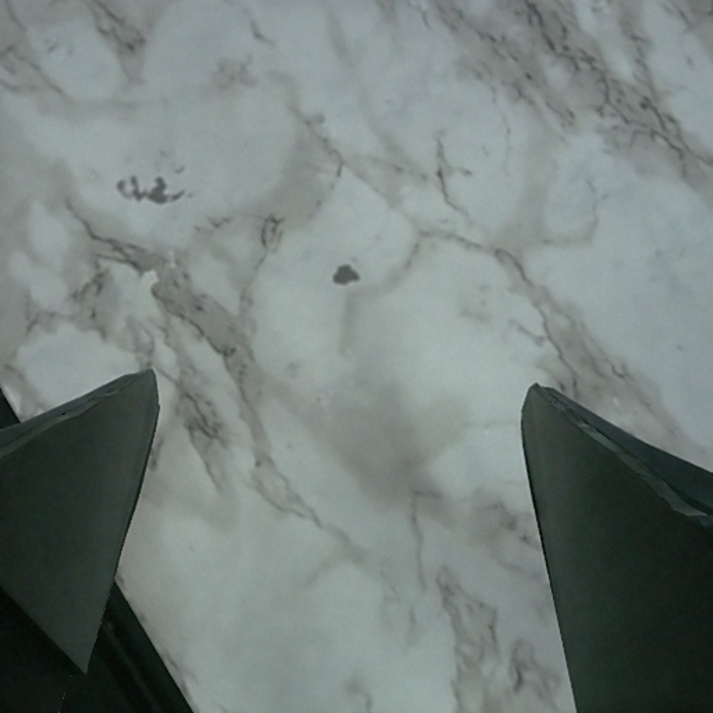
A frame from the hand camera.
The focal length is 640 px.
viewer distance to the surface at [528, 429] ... 143 millimeters
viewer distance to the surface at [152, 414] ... 146 millimeters
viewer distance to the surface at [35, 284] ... 249 millimeters
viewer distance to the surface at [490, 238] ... 245 millimeters
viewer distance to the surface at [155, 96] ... 246 millimeters
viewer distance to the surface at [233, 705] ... 254 millimeters
